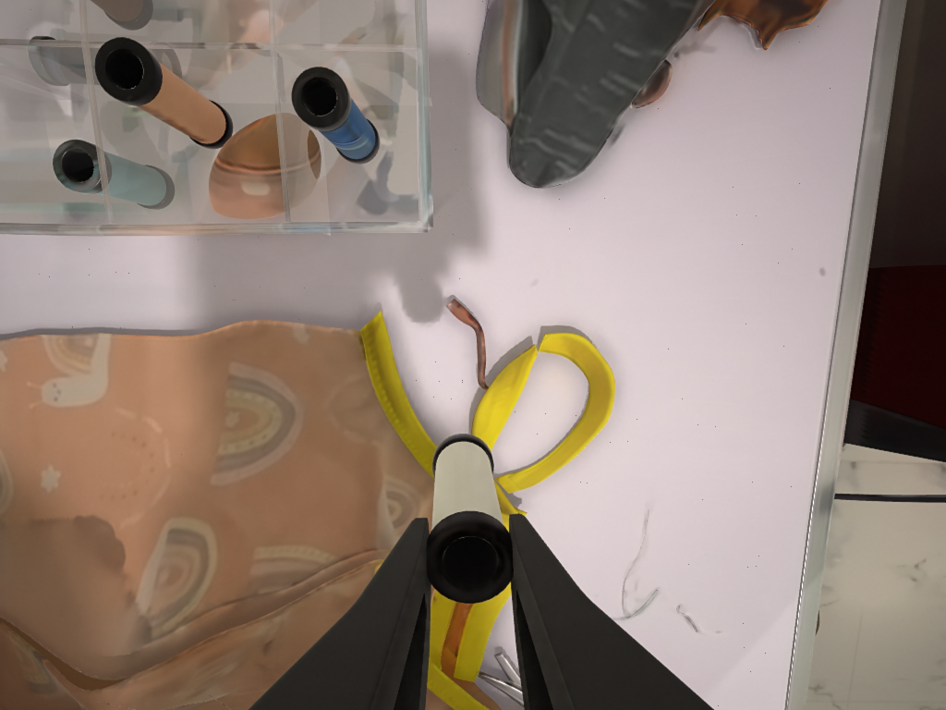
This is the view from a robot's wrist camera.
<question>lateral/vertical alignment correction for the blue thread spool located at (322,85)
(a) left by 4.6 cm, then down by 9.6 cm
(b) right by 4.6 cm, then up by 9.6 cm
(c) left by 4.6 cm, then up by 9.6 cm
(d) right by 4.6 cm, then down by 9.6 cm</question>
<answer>c</answer>
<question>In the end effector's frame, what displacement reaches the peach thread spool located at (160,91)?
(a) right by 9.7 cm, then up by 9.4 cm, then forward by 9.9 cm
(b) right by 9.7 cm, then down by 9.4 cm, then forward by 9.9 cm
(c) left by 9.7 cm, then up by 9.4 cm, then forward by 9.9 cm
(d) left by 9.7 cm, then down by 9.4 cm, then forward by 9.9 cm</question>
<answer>c</answer>
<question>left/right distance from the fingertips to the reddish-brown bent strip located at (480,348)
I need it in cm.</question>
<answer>Right by 0.7 cm</answer>
